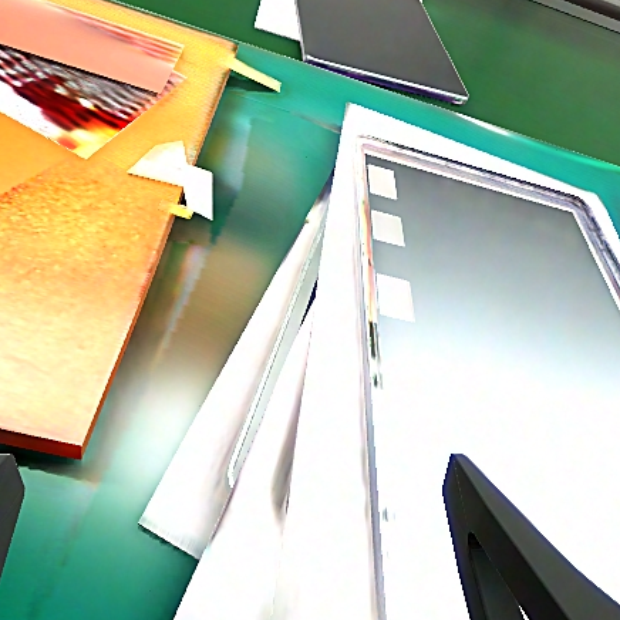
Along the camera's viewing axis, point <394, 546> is 18.3 cm out.
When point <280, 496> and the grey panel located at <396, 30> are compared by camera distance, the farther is the grey panel located at <396, 30>.
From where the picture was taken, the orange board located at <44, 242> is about 19.9 cm away.
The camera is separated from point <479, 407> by 22.8 cm.
